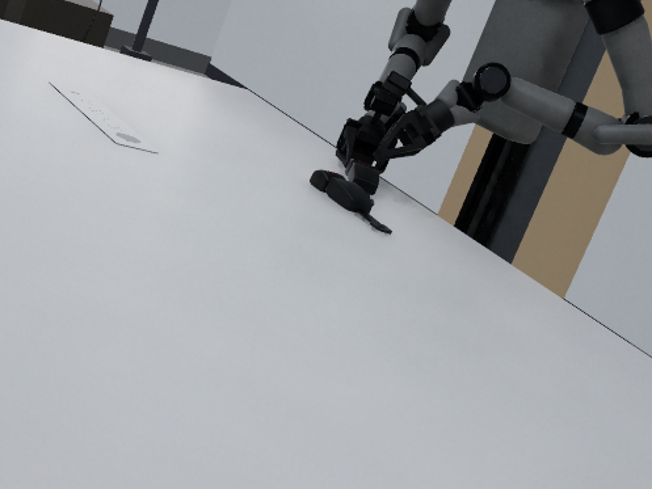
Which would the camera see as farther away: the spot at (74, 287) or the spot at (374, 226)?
The farther one is the spot at (374, 226).
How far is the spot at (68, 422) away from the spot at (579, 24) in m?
About 1.63 metres.
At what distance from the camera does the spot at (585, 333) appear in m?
About 1.74 metres from the camera.
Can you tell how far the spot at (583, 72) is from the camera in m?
Roughly 2.40 metres from the viewpoint.
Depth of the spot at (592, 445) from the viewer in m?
Estimated at 1.28 metres.
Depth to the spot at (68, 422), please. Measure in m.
I'd estimate 0.88 metres.
